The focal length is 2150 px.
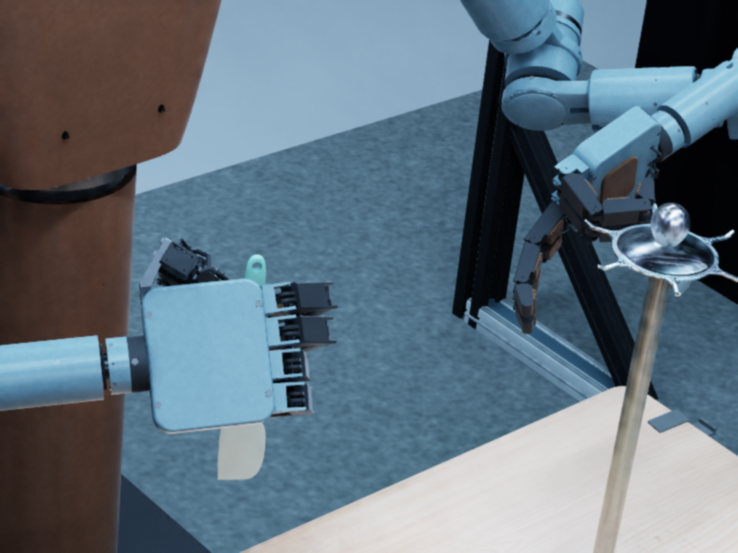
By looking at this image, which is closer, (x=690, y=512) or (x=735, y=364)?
(x=690, y=512)

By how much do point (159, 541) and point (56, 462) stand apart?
0.39m

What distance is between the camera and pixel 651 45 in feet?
11.61

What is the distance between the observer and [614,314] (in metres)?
3.20

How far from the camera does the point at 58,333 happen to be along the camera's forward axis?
1993 mm

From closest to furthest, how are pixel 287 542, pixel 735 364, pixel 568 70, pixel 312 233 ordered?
pixel 287 542 → pixel 568 70 → pixel 735 364 → pixel 312 233

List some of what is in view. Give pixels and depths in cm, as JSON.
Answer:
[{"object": "utensil stand", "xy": [668, 257], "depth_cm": 166.2}]

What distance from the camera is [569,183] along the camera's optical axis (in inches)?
78.74

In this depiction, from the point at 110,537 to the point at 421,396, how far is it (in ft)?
3.65

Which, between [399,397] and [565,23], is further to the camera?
[399,397]

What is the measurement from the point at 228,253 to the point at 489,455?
1508 mm

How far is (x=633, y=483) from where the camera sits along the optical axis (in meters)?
2.07

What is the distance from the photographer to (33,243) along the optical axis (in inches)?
76.33

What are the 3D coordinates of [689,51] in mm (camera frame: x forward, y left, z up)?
(3490, -521, 366)

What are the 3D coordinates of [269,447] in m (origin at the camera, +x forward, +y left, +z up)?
(3.088, 0.143, -0.247)

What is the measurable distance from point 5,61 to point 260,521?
1.28 m

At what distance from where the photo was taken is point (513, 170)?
329.9 centimetres

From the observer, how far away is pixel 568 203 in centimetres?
201.9
